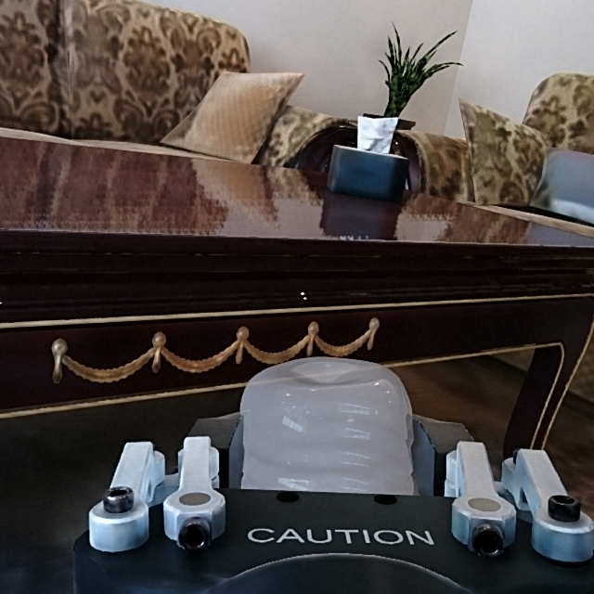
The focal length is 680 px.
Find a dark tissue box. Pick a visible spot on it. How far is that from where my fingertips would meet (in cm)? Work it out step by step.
Where the fingertips would meet: pixel (326, 419), depth ≈ 23.4 cm
Dark tissue box: pixel (384, 169), depth ≈ 134.9 cm
Ahead = object depth - fingertip depth = 134.9 - 23.4 = 111.5 cm
Right of the fingertips ≈ 16.4 cm
Down from the fingertips ≈ -29.7 cm
Distance = √(ahead² + right² + down²) = √(111.5² + 16.4² + (-29.7)²) = 116.5 cm
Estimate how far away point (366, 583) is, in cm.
8.4
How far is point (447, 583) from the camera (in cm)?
9.1
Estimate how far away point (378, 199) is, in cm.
136.5
